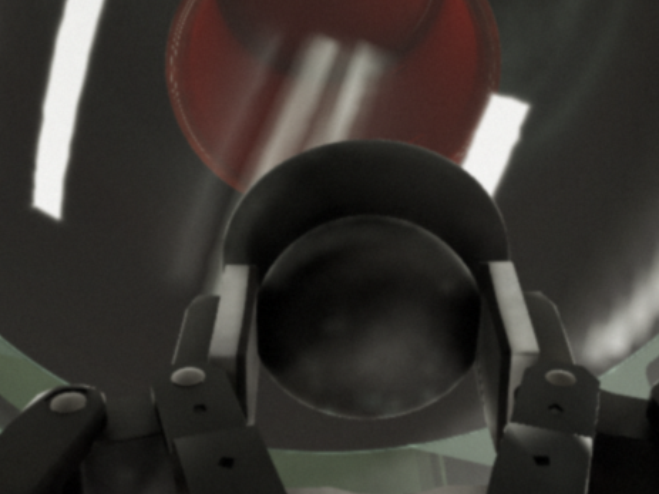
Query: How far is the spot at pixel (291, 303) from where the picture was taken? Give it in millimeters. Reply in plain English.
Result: Measured from the camera, the spot at pixel (291, 303) is 192 millimeters away.
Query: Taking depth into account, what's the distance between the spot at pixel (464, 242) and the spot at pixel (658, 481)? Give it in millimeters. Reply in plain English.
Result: The real-world distance between the spot at pixel (464, 242) and the spot at pixel (658, 481) is approximately 65 millimeters.
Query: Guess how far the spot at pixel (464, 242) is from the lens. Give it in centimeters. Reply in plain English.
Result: The depth of the spot at pixel (464, 242) is 20.9 centimeters.
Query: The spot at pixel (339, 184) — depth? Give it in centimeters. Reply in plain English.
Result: Seen from the camera, the spot at pixel (339, 184) lies at a depth of 20.2 centimeters.
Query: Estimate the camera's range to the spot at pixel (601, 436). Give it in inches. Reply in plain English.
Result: The range from the camera to the spot at pixel (601, 436) is 6.4 inches.
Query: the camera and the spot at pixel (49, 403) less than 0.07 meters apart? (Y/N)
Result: N
